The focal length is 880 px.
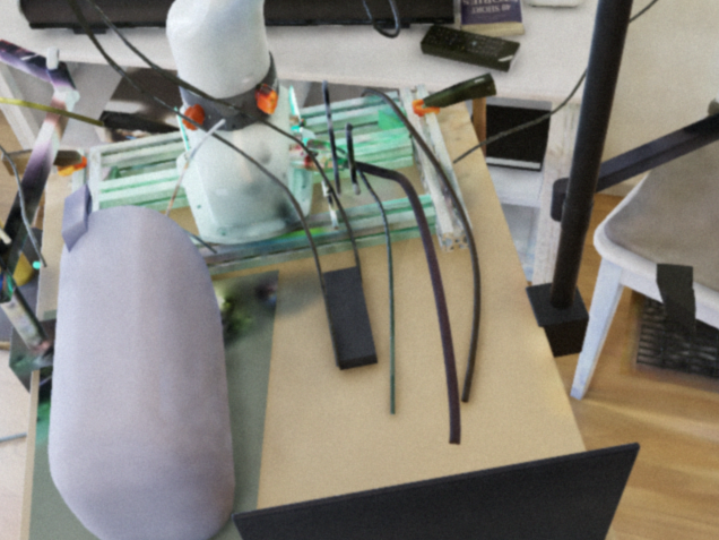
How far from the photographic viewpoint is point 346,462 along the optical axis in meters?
0.926

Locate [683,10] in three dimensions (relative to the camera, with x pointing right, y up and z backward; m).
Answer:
(0.610, 0.487, -1.709)

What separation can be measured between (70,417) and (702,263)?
3.349 ft

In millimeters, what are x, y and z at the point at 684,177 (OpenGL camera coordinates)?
(538, 153, -1490)

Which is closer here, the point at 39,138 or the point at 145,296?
the point at 145,296

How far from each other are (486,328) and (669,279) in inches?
11.37

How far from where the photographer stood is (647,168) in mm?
951

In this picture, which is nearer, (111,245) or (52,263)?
(111,245)

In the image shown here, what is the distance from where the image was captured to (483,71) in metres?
1.488

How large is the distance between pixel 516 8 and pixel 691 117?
572mm

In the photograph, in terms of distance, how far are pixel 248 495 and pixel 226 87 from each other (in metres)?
0.457

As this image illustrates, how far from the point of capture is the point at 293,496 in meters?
0.907

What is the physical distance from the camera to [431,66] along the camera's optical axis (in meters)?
1.510

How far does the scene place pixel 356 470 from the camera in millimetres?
919

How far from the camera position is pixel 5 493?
5.837ft

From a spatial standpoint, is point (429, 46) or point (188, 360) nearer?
point (188, 360)

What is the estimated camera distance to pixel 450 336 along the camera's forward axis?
976 mm

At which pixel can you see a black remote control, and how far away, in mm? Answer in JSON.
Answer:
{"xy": [481, 53], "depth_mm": 1476}
